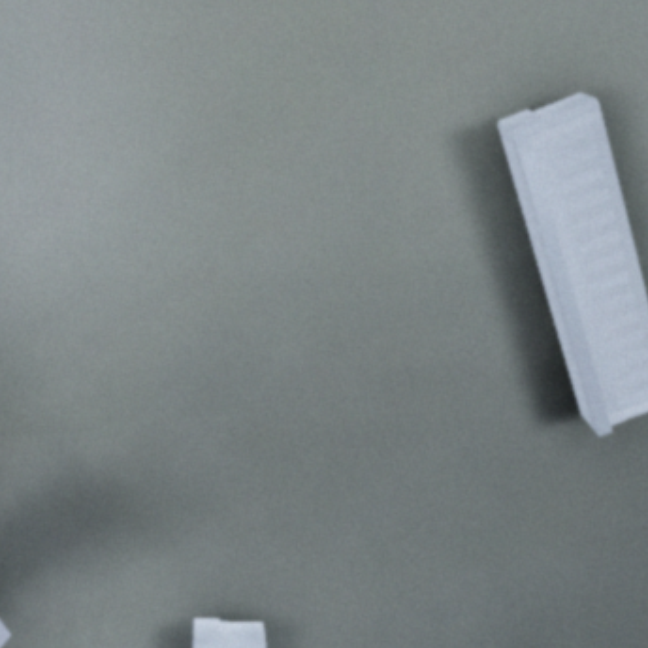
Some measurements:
How far off is the loose white connector at [577, 151] from whoever took this picture? [centimeters] Answer in a sentence. The range from the camera to the loose white connector at [577, 151] is 9.3 centimeters.
How far off is the point at [164, 238] from whoever took this picture? [centimeters] Answer in a sentence. The range from the camera to the point at [164, 238] is 9.5 centimeters.
How far off is the point at [421, 362] from whoever took this picture? [centimeters] Answer in a sentence. The range from the camera to the point at [421, 362] is 10.2 centimeters.
How far off is the point at [66, 611] from whoever took this picture? [centimeters] Answer in a sentence. The range from the camera to the point at [66, 611] is 10.7 centimeters.
How far off is the point at [236, 14] from whoever took this picture? [centimeters] Answer in a sentence. The range from the camera to the point at [236, 14] is 8.9 centimeters.
